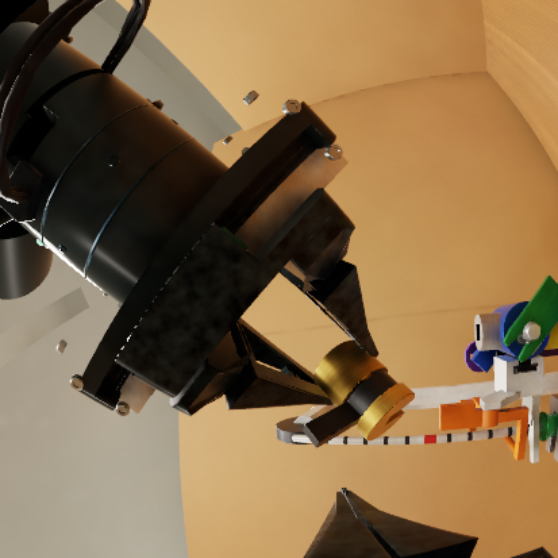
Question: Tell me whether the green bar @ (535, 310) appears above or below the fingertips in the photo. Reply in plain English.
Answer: The green bar @ (535, 310) appears above the fingertips in the photo.

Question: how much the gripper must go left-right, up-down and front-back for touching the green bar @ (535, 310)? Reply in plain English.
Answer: 11.2 centimetres right, 7.0 centimetres up and 3.0 centimetres forward in the gripper frame.

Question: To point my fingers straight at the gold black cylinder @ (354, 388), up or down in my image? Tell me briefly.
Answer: Up in the wrist-cam view.

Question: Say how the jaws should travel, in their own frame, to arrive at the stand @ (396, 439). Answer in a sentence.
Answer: Measured from the fingertips in the end effector's frame, the stand @ (396, 439) lies 4.8 centimetres right, 1.5 centimetres down and 7.8 centimetres forward.

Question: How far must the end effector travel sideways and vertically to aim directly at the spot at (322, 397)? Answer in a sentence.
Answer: Shift it 0.6 centimetres left and 3.1 centimetres up.

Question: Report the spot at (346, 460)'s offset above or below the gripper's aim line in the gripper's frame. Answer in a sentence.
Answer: The TCP, moving up or down in the end effector's frame to center on the spot at (346, 460), needs to go 19.4 centimetres down.

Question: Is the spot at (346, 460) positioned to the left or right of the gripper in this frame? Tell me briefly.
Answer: Right, that's it.

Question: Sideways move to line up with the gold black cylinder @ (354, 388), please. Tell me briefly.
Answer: Probably 0.7 centimetres right.

